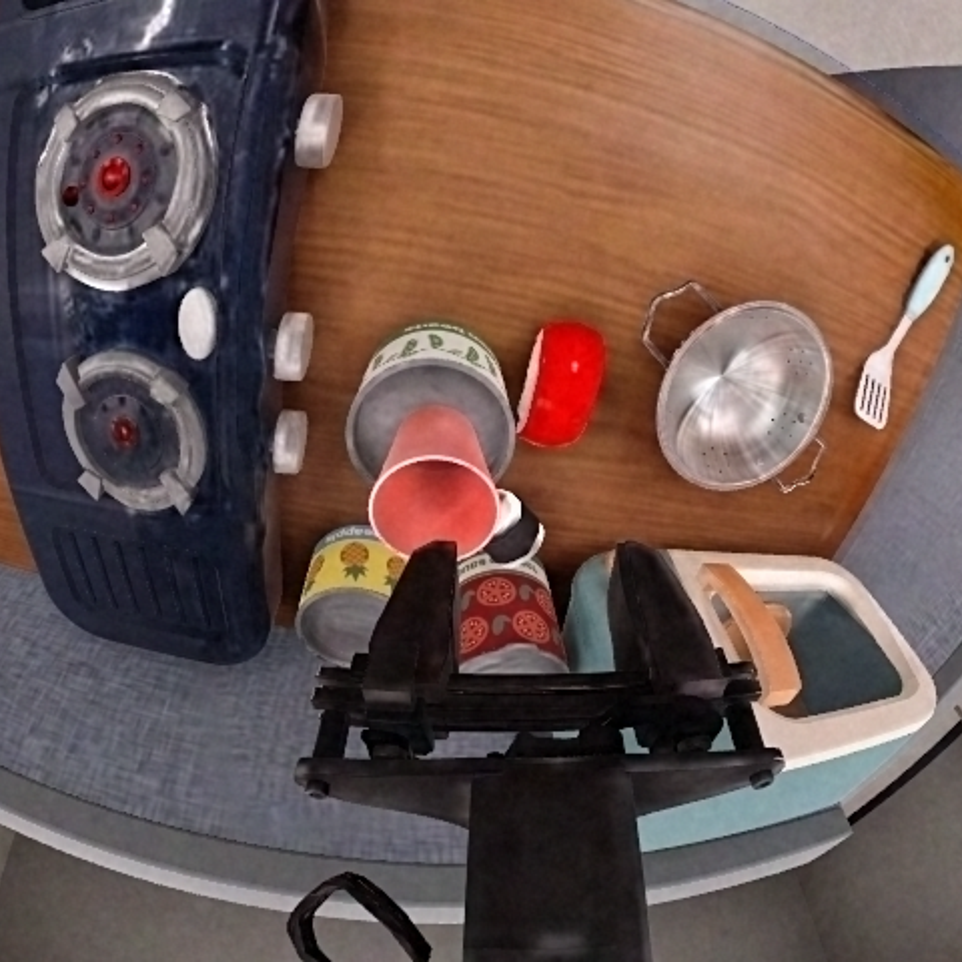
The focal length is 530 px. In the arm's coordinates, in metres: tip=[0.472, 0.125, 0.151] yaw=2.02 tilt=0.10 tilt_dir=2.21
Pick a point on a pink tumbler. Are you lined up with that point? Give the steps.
Pink tumbler: at (429, 467)
Where the gripper would land: (507, 442)
Offset right in the picture: about -0.032 m
Offset up in the picture: about -0.013 m
Picture right, in the arm's axes = (cos(yaw), sin(yaw)) = (cos(2.02), sin(2.02)) = (-0.434, 0.901)
Picture up, in the arm's axes = (-sin(yaw), cos(yaw)) = (-0.901, -0.434)
Move = offset right * picture right + offset up * picture up = -0.032 * (-0.434, 0.901) + (-0.013) * (-0.901, -0.434) = (0.026, -0.023) m
New position = tip + move = (0.472, 0.125) + (0.026, -0.023) = (0.498, 0.102) m
Length of the move = sqrt(0.026^2 + (-0.023)^2) = 0.035 m
Lined up (within 0.02 m)? 0.035 >= 0.02, so no
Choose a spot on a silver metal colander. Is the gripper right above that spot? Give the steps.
Silver metal colander: at (702, 391)
Where the gripper would land: (507, 442)
Offset right in the picture: about 0.105 m
Offset up in the picture: about -0.001 m
Picture right, in the arm's axes = (cos(yaw), sin(yaw)) = (cos(2.02), sin(2.02)) = (-0.434, 0.901)
Picture up, in the arm's axes = (-sin(yaw), cos(yaw)) = (-0.901, -0.434)
Move = offset right * picture right + offset up * picture up = 0.105 * (-0.434, 0.901) + (-0.001) * (-0.901, -0.434) = (-0.045, 0.095) m
New position = tip + move = (0.472, 0.125) + (-0.045, 0.095) = (0.427, 0.220) m
Length of the move = sqrt((-0.045)^2 + 0.095^2) = 0.105 m
Lined up (within 0.02 m)? 0.105 >= 0.02, so no
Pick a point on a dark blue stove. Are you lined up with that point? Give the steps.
Dark blue stove: at (145, 351)
Where the gripper would land: (507, 442)
Offset right in the picture: about -0.147 m
Offset up in the picture: about 0.049 m
Picture right, in the arm's axes = (cos(yaw), sin(yaw)) = (cos(2.02), sin(2.02)) = (-0.434, 0.901)
Picture up, in the arm's axes = (-sin(yaw), cos(yaw)) = (-0.901, -0.434)
Move = offset right * picture right + offset up * picture up = -0.147 * (-0.434, 0.901) + 0.049 * (-0.901, -0.434) = (0.020, -0.154) m
New position = tip + move = (0.472, 0.125) + (0.020, -0.154) = (0.492, -0.029) m
Length of the move = sqrt(0.020^2 + (-0.154)^2) = 0.155 m
Lined up (within 0.02 m)? 0.155 >= 0.02, so no
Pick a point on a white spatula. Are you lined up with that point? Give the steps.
White spatula: at (932, 275)
Where the gripper would land: (507, 442)
Offset right in the picture: about 0.252 m
Offset up in the picture: about 0.081 m
Picture right, in the arm's axes = (cos(yaw), sin(yaw)) = (cos(2.02), sin(2.02)) = (-0.434, 0.901)
Picture up, in the arm's axes = (-sin(yaw), cos(yaw)) = (-0.901, -0.434)
Move = offset right * picture right + offset up * picture up = 0.252 * (-0.434, 0.901) + 0.081 * (-0.901, -0.434) = (-0.182, 0.192) m
New position = tip + move = (0.472, 0.125) + (-0.182, 0.192) = (0.290, 0.317) m
Length of the move = sqrt((-0.182)^2 + 0.192^2) = 0.265 m
Lined up (within 0.02 m)? 0.265 >= 0.02, so no
